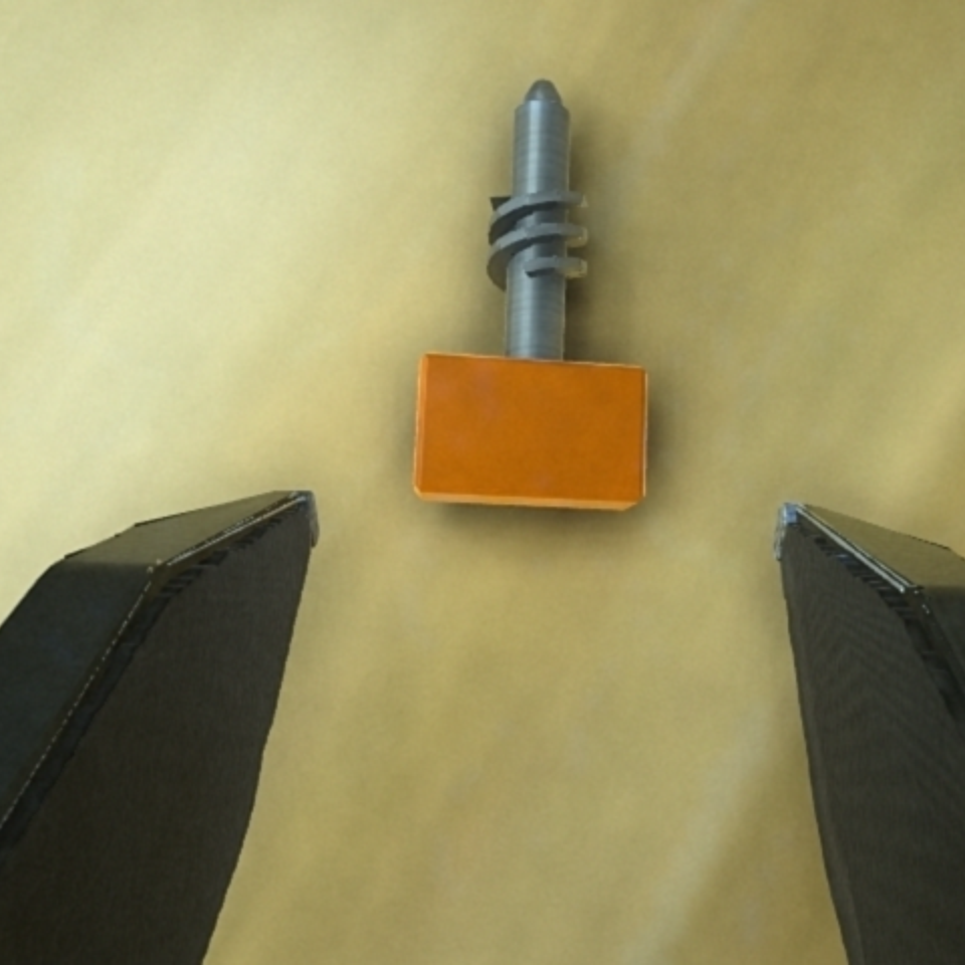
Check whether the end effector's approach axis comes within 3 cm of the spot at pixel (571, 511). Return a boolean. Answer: true
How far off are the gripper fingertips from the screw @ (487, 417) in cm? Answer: Around 1.8 cm, I'd say.
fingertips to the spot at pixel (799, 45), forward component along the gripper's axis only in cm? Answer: Still 6.0 cm.
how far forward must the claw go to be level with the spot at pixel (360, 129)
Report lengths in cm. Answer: About 5.1 cm.
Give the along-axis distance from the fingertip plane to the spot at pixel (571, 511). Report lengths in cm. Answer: Close to 1.9 cm.
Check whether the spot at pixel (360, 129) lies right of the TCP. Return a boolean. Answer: false
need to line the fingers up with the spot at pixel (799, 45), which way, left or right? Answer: Confirmed: right.
